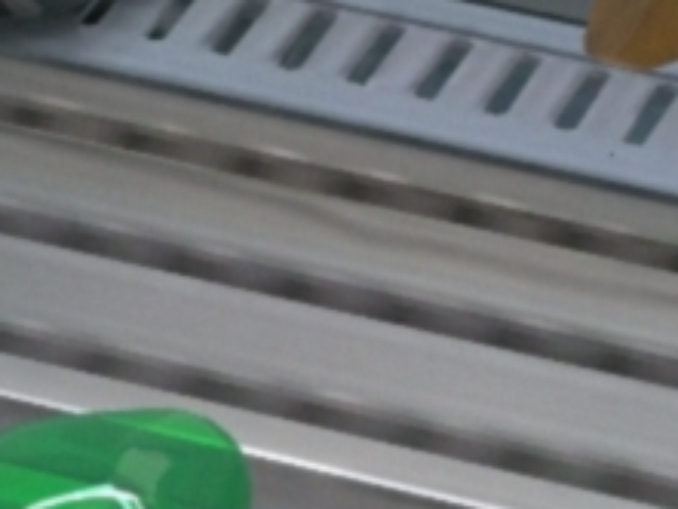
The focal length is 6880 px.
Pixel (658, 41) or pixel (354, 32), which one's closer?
Pixel (658, 41).
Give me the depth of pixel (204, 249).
997mm.
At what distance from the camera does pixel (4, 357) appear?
968mm.
